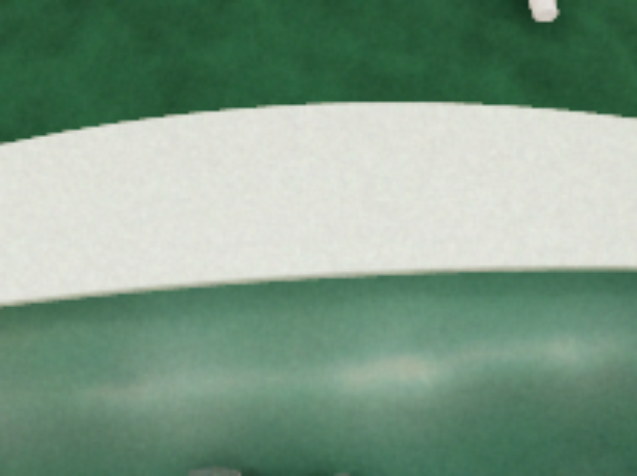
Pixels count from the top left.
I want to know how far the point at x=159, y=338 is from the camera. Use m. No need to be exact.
Somewhere near 0.14 metres.
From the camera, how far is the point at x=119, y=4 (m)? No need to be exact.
0.16 metres from the camera.
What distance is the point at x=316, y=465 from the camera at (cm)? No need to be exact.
Somewhere near 13 centimetres.
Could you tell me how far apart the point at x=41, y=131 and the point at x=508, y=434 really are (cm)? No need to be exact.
About 16 centimetres apart.
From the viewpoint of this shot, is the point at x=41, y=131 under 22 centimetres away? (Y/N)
Y
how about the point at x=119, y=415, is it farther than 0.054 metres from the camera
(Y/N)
Y
